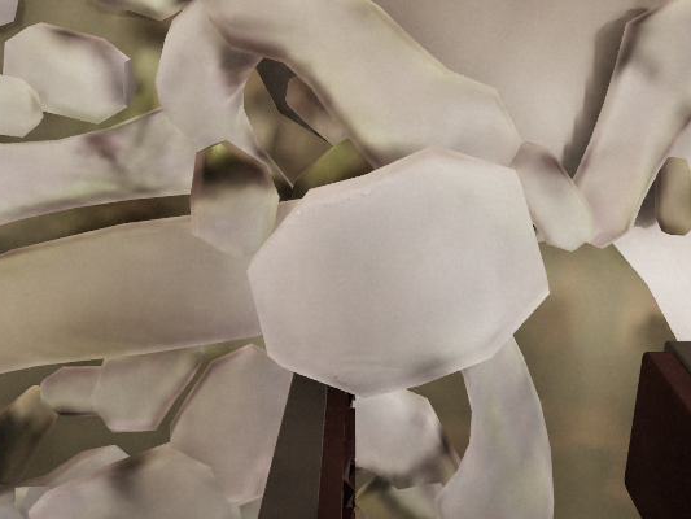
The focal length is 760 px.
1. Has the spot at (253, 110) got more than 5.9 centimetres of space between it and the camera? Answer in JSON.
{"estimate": true}
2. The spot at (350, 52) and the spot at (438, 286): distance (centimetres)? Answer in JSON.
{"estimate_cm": 3.1}
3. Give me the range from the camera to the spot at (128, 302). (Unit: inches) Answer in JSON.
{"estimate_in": 3.5}
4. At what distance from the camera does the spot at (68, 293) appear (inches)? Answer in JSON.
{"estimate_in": 3.5}
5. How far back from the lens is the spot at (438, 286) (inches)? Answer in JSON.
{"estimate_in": 2.5}
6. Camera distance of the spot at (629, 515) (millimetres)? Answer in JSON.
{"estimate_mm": 115}
